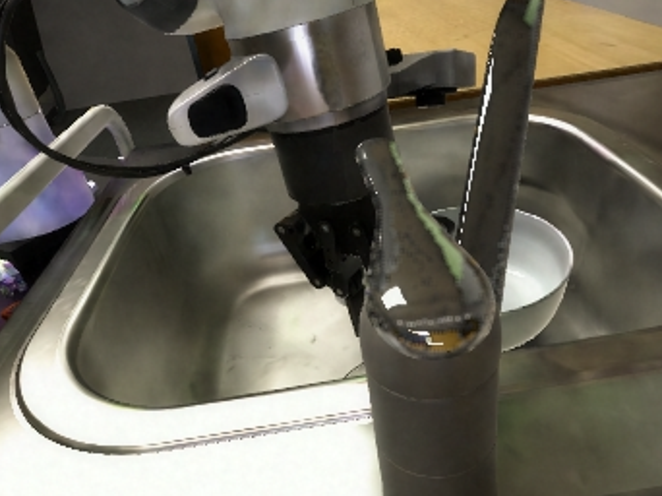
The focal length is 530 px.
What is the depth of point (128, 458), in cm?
24.3
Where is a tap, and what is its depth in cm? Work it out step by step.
Location: (453, 425)
Edge pixels: (372, 415), (496, 415)
Apparent size = 496 - 372 = 124 px
Actual size ≈ 4.0 cm
Distance from the camera = focal length · actual size / apparent size = 530 · 4.0 / 124 = 17.1 cm
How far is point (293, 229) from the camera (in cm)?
37.9
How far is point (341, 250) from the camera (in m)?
0.367
